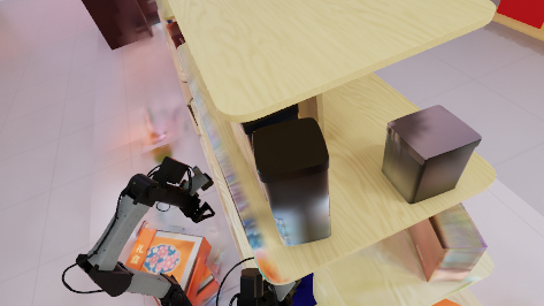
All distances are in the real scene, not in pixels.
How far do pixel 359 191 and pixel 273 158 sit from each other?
32.7 centimetres

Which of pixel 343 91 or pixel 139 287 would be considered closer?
pixel 139 287

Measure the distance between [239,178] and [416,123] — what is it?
0.449 m

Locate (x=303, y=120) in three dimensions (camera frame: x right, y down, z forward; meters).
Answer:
(0.056, -0.059, 0.549)

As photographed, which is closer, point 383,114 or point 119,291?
point 119,291

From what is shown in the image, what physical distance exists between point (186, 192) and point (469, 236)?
0.732m

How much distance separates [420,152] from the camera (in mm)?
582

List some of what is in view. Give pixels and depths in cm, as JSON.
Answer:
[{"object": "dark tea tin", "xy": [308, 221], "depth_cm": 60.5}]

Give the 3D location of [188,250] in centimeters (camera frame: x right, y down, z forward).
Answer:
(-39.0, 45.1, 140.0)

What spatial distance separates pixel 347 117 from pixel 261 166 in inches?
19.51

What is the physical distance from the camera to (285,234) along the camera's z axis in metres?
0.634

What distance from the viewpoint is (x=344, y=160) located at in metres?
0.808

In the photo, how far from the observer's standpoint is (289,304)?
0.802 meters

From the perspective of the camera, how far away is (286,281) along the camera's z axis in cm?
63.1

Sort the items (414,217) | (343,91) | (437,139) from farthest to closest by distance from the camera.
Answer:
1. (343,91)
2. (414,217)
3. (437,139)

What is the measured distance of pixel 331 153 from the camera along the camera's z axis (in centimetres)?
83.0

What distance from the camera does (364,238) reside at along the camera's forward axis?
663 millimetres

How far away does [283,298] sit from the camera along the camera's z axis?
2.639 feet
